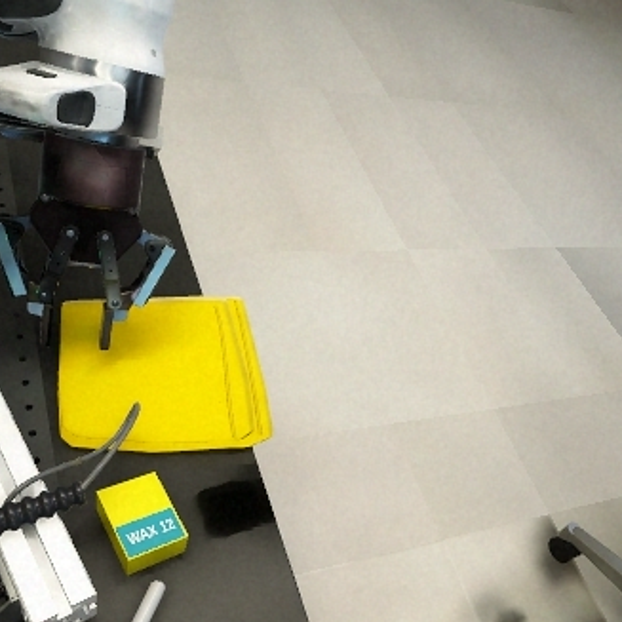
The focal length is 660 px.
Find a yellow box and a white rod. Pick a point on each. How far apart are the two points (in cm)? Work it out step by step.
Yellow box: pixel (139, 533), depth ≈ 47.9 cm
White rod: pixel (143, 621), depth ≈ 45.8 cm
Gap in the image plane ≈ 5.6 cm
Depth gap = 47.9 - 45.8 = 2.1 cm
Straight-line distance = √(gap in the image plane² + depth gap²) = √(5.6² + 2.1²) = 6.0 cm
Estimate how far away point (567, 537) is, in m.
1.43
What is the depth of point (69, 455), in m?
0.53
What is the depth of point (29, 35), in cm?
53.4
